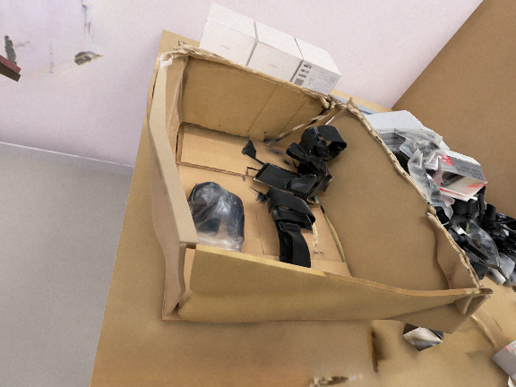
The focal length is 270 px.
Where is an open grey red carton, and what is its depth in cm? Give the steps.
Location: (464, 173)
Edges: (450, 196), (463, 155)
Apparent size = sqrt((463 - 450)^2 + (196 - 155)^2) = 43 px
Real size: about 10.4 cm
Depth = focal length * real size / apparent size = 270 * 10.4 / 43 = 65.3 cm
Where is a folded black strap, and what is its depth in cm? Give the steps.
Location: (292, 186)
Edges: (253, 178), (318, 191)
Apparent size = sqrt((318 - 253)^2 + (191 - 178)^2) = 66 px
Real size: about 12.7 cm
Depth = focal length * real size / apparent size = 270 * 12.7 / 66 = 52.0 cm
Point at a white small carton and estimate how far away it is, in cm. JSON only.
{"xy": [514, 356], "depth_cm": 43.0}
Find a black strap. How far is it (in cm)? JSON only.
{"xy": [299, 255], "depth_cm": 40.1}
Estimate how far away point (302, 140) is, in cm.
54.0
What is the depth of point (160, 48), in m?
0.821
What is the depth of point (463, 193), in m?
0.611
